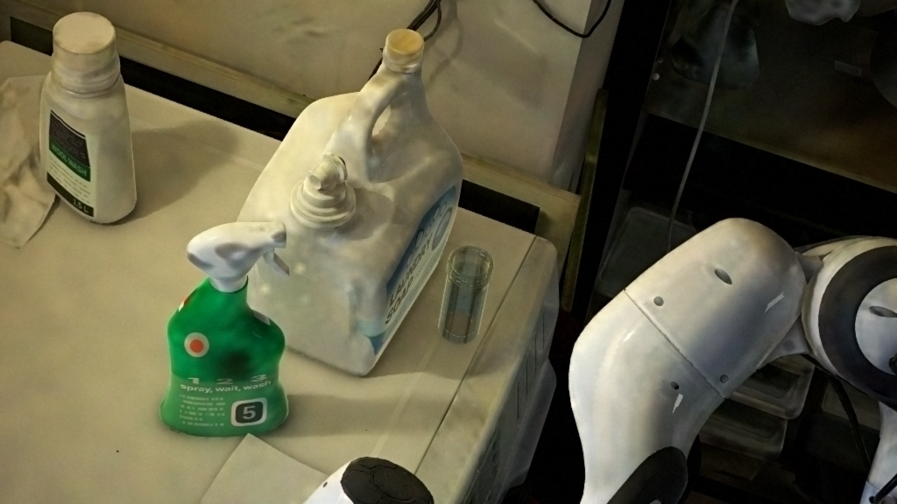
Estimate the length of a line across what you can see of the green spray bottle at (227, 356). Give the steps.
Real size ~ 10.2 cm
Edges: (169, 358), (281, 355)
Size in the image = sqrt((281 - 169)**2 + (358 - 355)**2) = 112 px
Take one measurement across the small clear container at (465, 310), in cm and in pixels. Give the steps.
Real size ~ 4.2 cm
Edges: (444, 291), (485, 298)
Size in the image = sqrt((485 - 444)**2 + (298 - 291)**2) = 42 px
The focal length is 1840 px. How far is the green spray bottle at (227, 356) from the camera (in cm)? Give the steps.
Depth = focal length * real size / size in the image = 1840 * 10.2 / 112 = 167.6 cm
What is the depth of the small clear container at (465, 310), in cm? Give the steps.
Depth = focal length * real size / size in the image = 1840 * 4.2 / 42 = 184.0 cm
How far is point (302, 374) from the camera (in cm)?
181.6
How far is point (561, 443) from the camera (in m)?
2.44
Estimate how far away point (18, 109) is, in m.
1.97
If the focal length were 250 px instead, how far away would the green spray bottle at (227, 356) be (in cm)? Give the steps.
Depth = focal length * real size / size in the image = 250 * 10.2 / 112 = 22.8 cm
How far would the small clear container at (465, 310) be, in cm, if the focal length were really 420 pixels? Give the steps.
Depth = focal length * real size / size in the image = 420 * 4.2 / 42 = 42.0 cm
